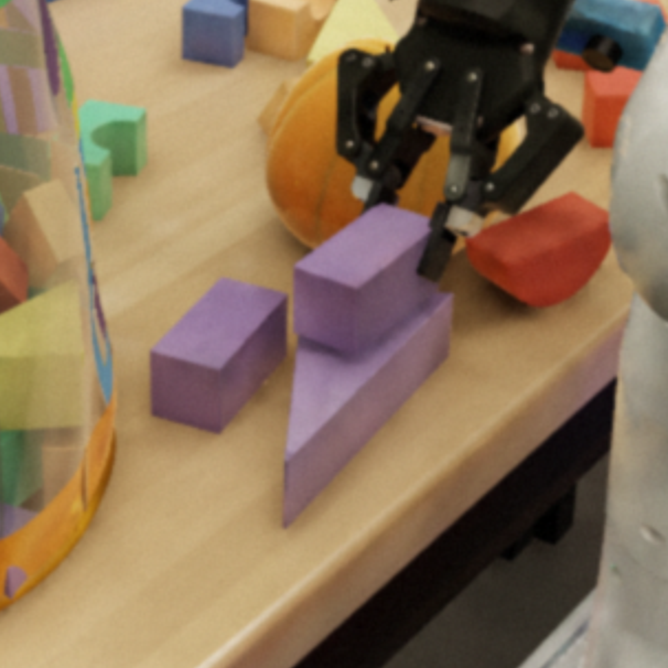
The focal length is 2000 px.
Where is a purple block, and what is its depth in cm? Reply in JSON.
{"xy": [214, 373], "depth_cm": 94.0}
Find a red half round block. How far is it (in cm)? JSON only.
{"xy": [565, 256], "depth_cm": 106.8}
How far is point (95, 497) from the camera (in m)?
0.898
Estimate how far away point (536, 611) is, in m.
2.371
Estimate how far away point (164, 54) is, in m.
1.333
